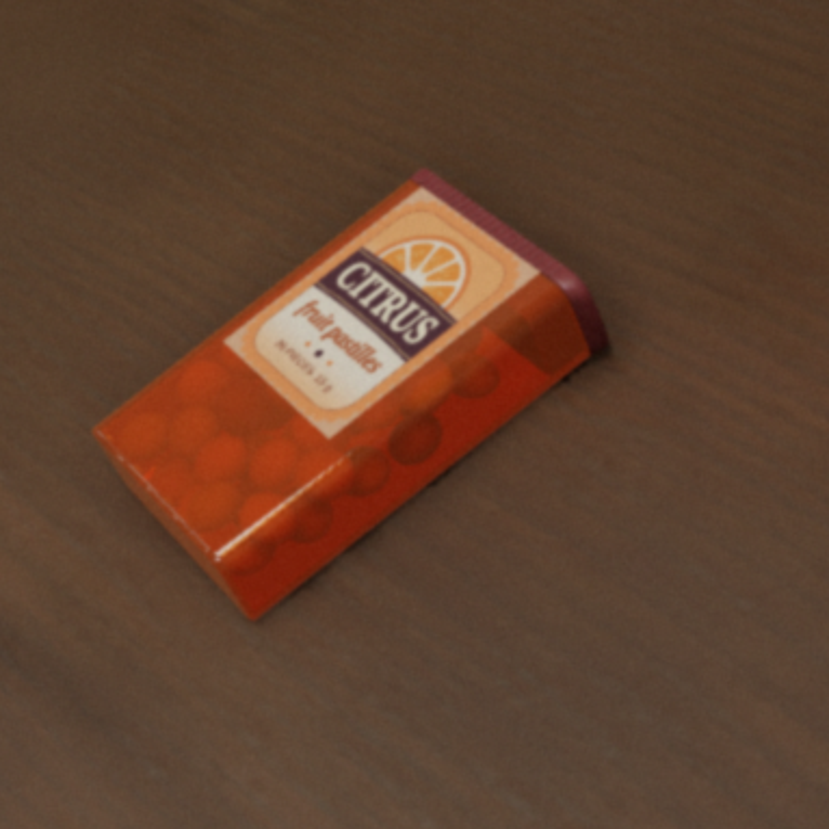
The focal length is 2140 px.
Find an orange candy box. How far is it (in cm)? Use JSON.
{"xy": [286, 418], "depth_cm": 29.1}
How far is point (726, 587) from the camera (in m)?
0.263
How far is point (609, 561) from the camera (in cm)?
27.3
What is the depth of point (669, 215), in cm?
30.8
